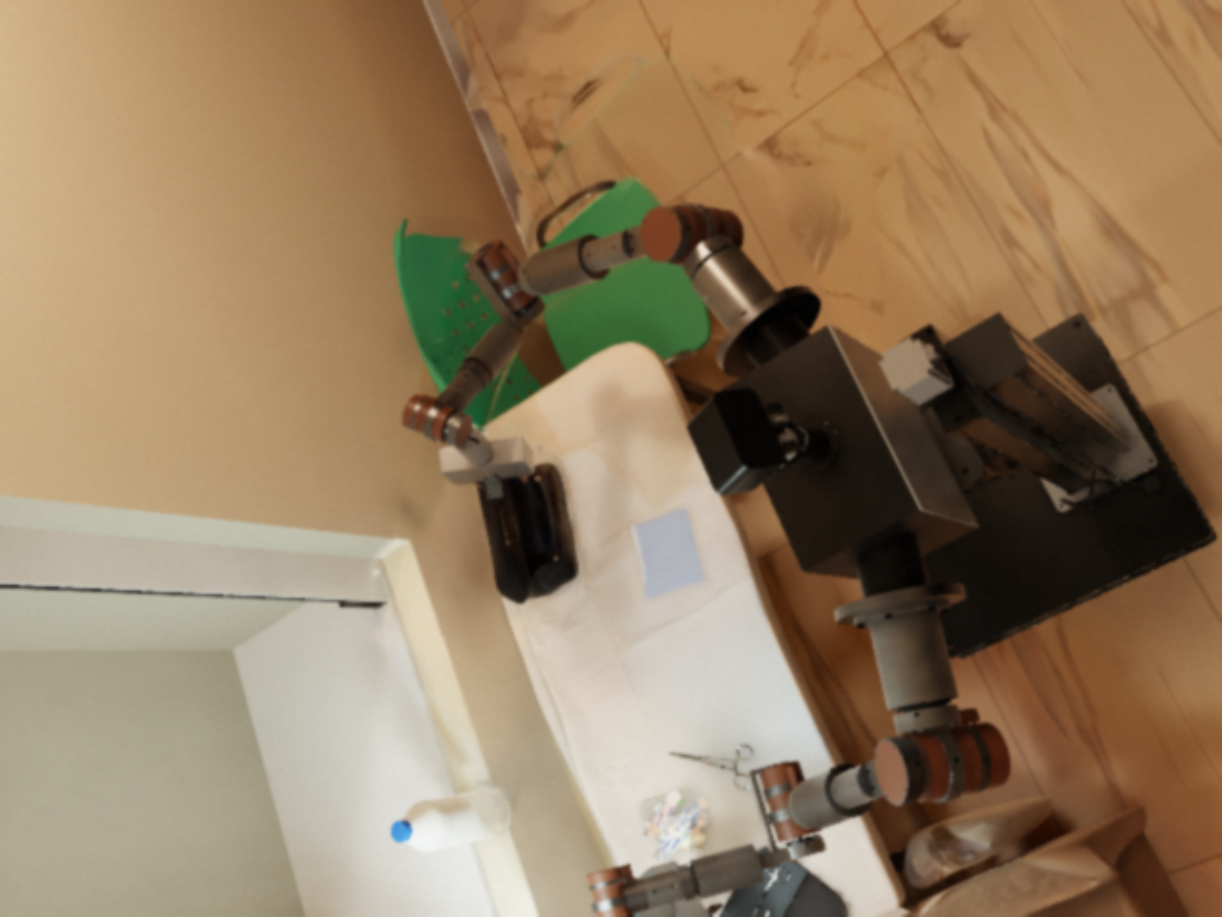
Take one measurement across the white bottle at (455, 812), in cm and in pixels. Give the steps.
Physical size: about 7.8 cm
Opposite edges: (452, 795), (461, 844)
Size in the image = sqrt((461 - 452)^2 + (844 - 795)^2) = 50 px
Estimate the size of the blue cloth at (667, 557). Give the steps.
Physical size: about 13.8 cm
Opposite edges: (657, 517), (675, 590)
Size in the image = sqrt((675 - 657)^2 + (590 - 517)^2) = 75 px
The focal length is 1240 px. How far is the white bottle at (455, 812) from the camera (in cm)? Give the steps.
Depth = focal length * physical size / size in the image = 1240 * 7.8 / 50 = 193.4 cm
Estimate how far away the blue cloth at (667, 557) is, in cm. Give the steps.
Depth = focal length * physical size / size in the image = 1240 * 13.8 / 75 = 228.2 cm
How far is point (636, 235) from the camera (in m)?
1.897
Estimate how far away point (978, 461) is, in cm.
182.1
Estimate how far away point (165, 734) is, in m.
2.196
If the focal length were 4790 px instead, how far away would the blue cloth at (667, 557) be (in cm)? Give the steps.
Depth = focal length * physical size / size in the image = 4790 * 13.8 / 75 = 881.4 cm
